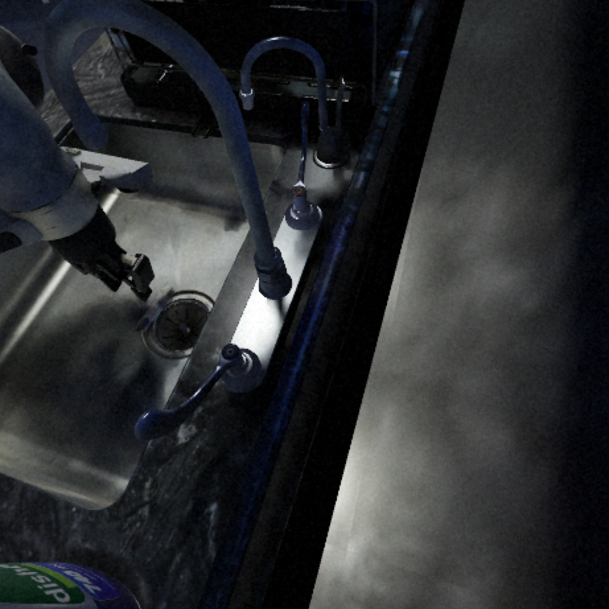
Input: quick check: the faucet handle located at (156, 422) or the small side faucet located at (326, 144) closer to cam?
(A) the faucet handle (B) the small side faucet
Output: (A) the faucet handle
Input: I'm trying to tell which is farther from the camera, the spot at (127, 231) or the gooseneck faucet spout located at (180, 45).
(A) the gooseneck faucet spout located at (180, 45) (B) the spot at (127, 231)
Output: (B) the spot at (127, 231)
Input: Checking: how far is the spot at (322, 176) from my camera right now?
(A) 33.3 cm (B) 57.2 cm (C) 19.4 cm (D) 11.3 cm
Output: (B) 57.2 cm
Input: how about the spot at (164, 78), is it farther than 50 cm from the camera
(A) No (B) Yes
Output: (B) Yes
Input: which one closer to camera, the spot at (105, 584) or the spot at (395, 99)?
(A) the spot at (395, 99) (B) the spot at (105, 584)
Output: (B) the spot at (105, 584)
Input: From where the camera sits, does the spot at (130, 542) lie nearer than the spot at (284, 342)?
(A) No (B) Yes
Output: (B) Yes
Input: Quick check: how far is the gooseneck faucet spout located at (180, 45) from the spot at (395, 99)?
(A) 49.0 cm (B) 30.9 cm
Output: (B) 30.9 cm
